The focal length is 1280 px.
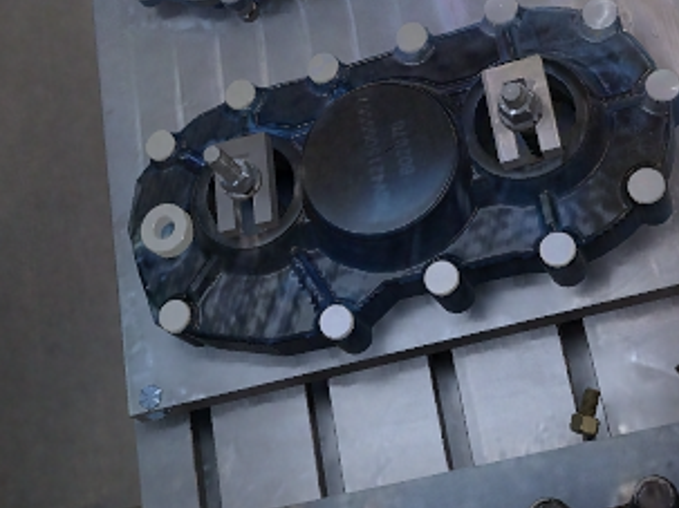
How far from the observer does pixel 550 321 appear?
934 millimetres

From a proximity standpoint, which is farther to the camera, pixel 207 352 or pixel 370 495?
pixel 207 352

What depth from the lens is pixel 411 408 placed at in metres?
0.96

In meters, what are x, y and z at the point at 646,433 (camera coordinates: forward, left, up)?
(0.870, -0.207, -0.121)

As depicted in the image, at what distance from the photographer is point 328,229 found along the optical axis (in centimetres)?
92.4

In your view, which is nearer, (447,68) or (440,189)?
(440,189)

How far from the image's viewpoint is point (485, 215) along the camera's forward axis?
0.91 metres

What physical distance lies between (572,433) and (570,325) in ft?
0.30

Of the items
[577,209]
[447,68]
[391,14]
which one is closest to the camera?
[577,209]

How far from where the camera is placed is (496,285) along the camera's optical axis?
0.94 metres

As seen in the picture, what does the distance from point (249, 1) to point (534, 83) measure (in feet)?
0.91

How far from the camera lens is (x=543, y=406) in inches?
36.57

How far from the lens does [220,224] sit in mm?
944

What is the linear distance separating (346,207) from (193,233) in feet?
0.46

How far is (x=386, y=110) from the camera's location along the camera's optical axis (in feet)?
3.05

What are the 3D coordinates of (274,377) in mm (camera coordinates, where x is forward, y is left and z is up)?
(975, 50, -94)

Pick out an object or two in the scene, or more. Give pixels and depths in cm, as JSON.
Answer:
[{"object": "steel clamp", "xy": [532, 68], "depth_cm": 89.6}, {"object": "dark blue casting", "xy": [395, 126], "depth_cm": 92.2}]

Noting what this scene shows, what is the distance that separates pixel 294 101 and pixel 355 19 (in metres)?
0.10
